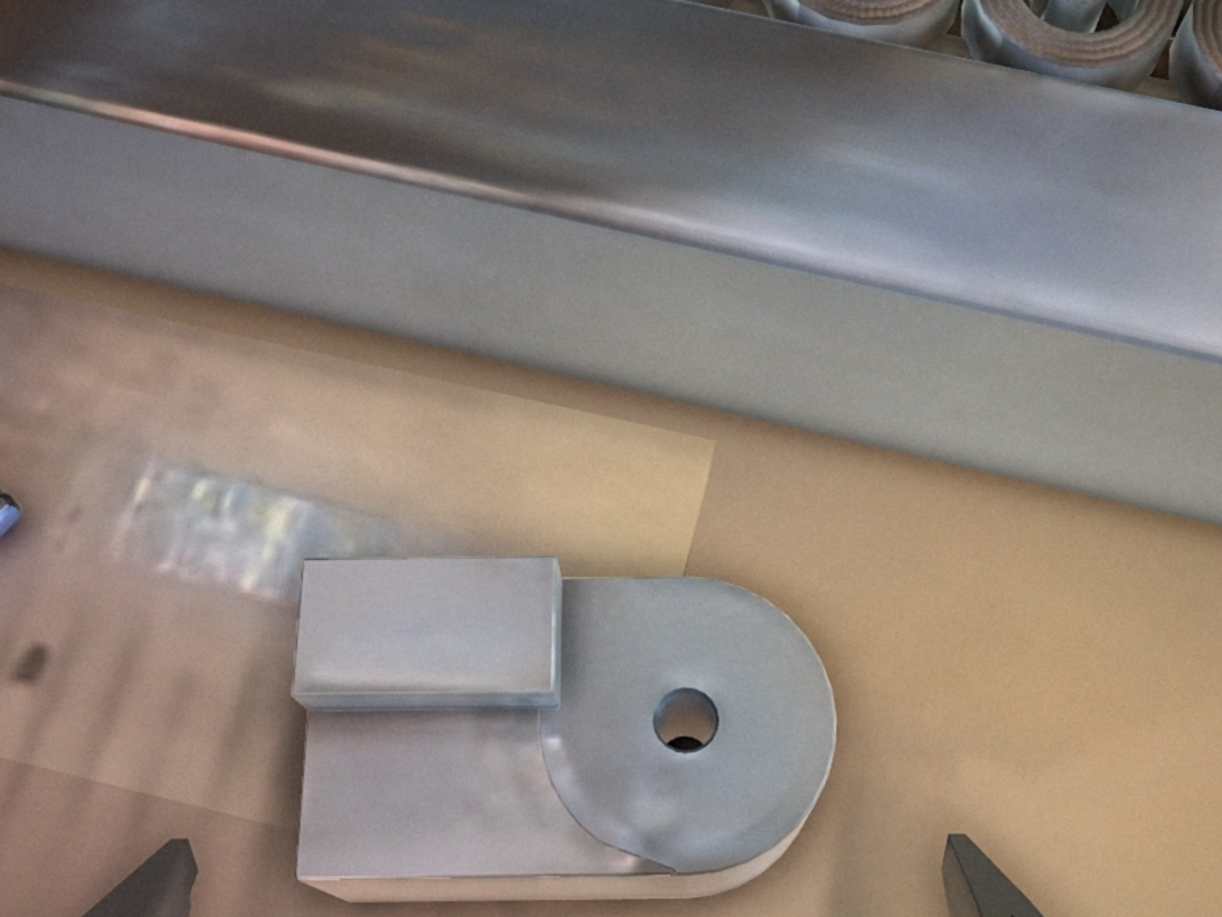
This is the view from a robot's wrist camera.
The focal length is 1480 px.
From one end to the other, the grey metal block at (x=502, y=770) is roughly 5 cm.
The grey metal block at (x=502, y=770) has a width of 3 cm.
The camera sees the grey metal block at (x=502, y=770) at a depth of 13 cm.
